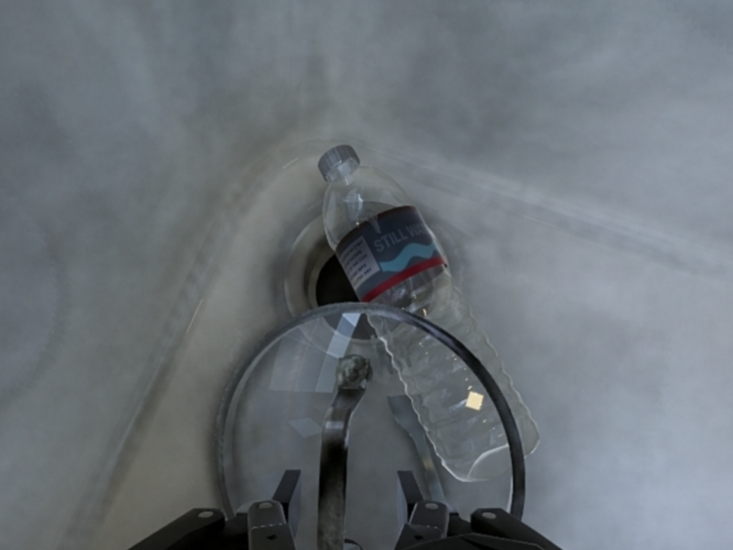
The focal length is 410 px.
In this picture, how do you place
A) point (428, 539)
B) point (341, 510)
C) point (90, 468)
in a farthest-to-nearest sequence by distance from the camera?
1. point (90, 468)
2. point (341, 510)
3. point (428, 539)

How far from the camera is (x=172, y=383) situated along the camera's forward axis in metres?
0.252

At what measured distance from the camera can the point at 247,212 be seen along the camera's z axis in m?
0.283

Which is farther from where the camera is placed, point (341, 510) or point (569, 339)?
point (569, 339)

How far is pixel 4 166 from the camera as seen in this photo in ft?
0.381

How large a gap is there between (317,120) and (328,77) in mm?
41

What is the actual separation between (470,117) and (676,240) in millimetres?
168

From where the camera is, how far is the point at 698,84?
7.23 inches

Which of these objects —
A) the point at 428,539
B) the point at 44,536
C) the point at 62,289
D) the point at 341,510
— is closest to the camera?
the point at 428,539

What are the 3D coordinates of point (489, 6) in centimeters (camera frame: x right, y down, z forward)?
(5.3, -11.6, 18.0)

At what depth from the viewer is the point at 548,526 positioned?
0.250 metres

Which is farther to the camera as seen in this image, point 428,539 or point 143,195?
point 143,195

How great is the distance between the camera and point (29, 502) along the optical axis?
0.179 meters

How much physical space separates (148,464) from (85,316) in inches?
4.57

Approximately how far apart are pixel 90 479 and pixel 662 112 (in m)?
0.351

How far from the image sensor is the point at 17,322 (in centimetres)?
13.9

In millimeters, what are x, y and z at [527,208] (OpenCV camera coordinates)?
(113, -47, 295)

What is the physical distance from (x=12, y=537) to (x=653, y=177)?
1.205ft

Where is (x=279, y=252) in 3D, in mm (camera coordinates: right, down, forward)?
(-61, -16, 281)

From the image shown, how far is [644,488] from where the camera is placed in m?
0.258

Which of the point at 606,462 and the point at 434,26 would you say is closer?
the point at 434,26

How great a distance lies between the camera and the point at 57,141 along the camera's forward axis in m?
0.131

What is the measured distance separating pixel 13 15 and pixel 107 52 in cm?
3.4
